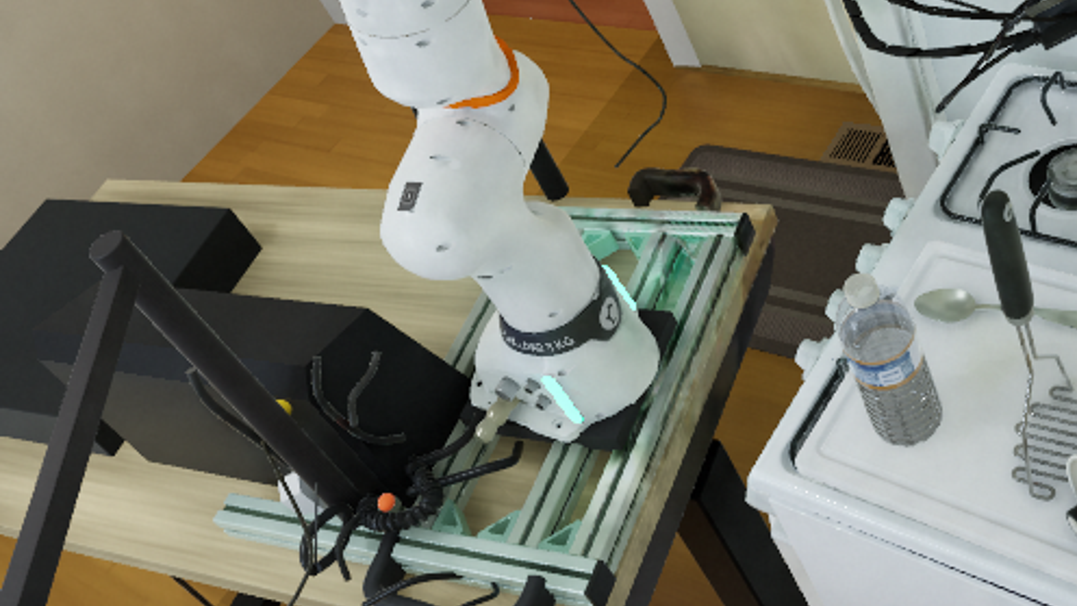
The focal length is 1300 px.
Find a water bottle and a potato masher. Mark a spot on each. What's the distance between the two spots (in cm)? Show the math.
Water bottle: at (880, 357), depth ≈ 106.2 cm
Potato masher: at (995, 237), depth ≈ 92.1 cm
Difference in the image plane ≈ 12.1 cm
Depth difference = 106.2 - 92.1 = 14.1 cm
Distance = sqrt(difference in the image plane^2 + depth difference^2) = sqrt(12.1^2 + 14.1^2) = 18.6 cm
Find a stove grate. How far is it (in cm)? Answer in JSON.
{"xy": [1041, 235], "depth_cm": 133.3}
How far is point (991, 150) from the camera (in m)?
1.466
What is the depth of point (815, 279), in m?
2.652
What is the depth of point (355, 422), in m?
1.312
